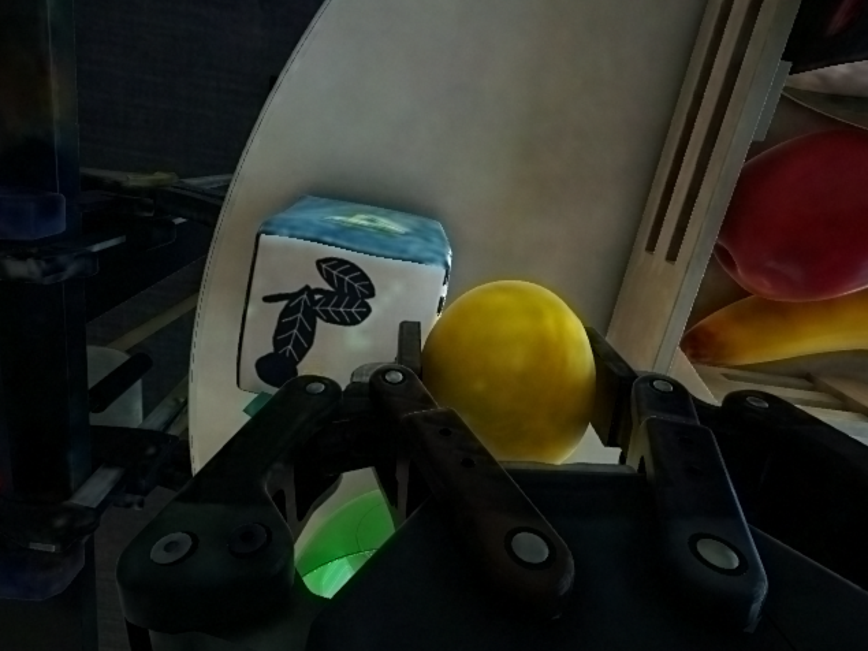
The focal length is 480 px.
* **the red apple located at <839, 193> from fingertips, gripper axes:** Right by 5.7 inches; up by 1.9 inches; forward by 1.9 inches.
* **remaining stroke from the fingertips to the yellow banana located at <714, 341>:** 3.2 inches.
* **sideways offset of the yellow banana located at <714, 341> from fingertips:** Right by 5.1 inches.
